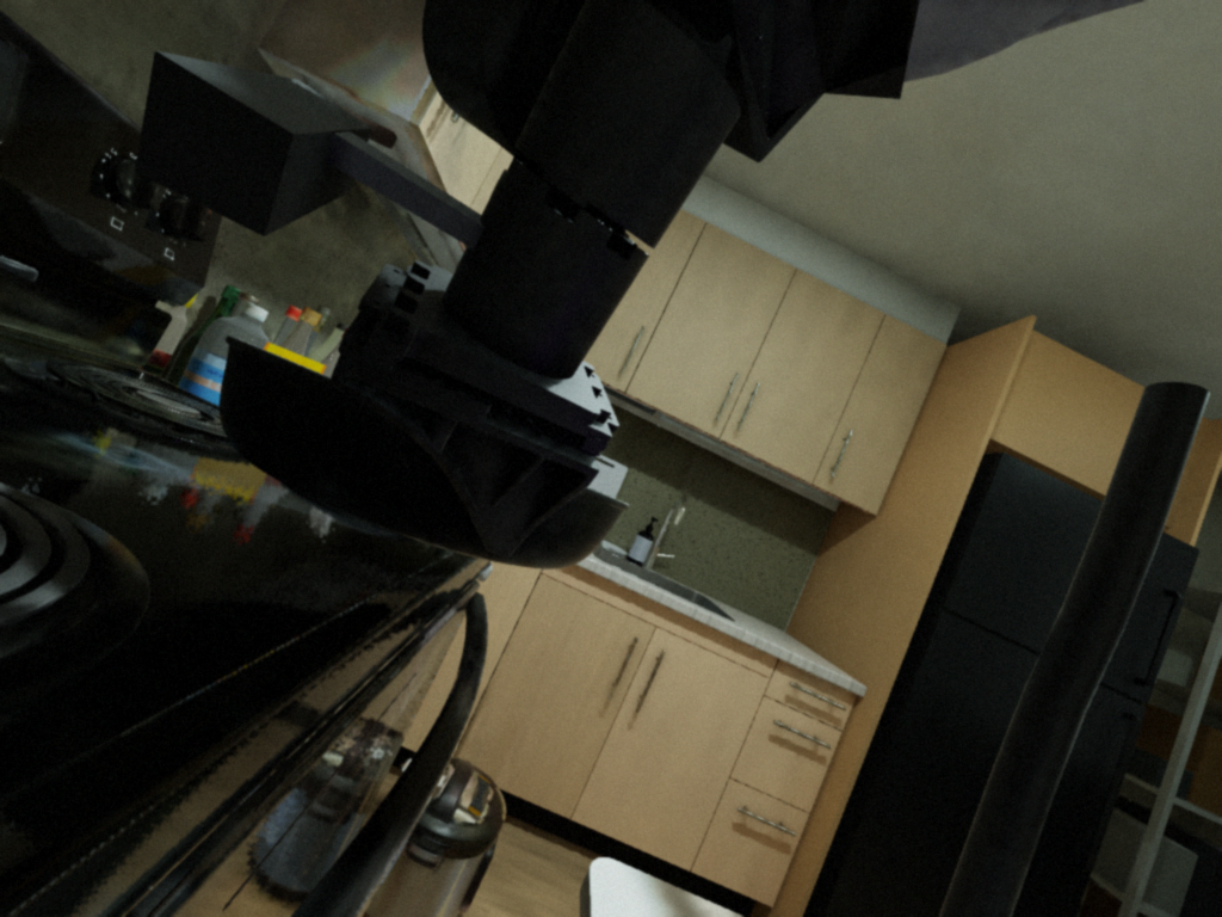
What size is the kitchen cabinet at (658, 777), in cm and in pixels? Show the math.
Actual size: about 64.0 cm
Edges: (629, 845), (714, 652)
Size in pixels = sqrt((714 - 629)^2 + (845 - 652)^2) = 211 px
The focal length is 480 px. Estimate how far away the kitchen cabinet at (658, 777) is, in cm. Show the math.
Depth = focal length * actual size / size in pixels = 480 * 64.0 / 211 = 145.6 cm
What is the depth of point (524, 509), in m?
0.223
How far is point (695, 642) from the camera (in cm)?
153.8
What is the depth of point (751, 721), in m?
1.537
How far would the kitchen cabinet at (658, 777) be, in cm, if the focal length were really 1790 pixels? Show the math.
Depth = focal length * actual size / size in pixels = 1790 * 64.0 / 211 = 542.9 cm
